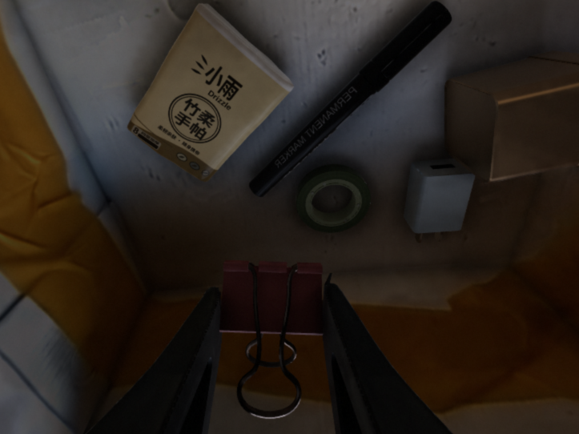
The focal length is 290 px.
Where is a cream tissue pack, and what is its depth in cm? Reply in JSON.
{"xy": [228, 93], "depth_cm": 14.1}
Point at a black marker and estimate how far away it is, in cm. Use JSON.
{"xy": [359, 87], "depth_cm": 15.0}
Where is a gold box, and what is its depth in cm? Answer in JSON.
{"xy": [528, 114], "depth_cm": 12.3}
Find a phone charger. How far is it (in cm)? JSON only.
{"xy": [439, 210], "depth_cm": 17.8}
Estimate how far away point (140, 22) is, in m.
0.149
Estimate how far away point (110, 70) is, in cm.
16.0
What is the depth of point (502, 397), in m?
0.151
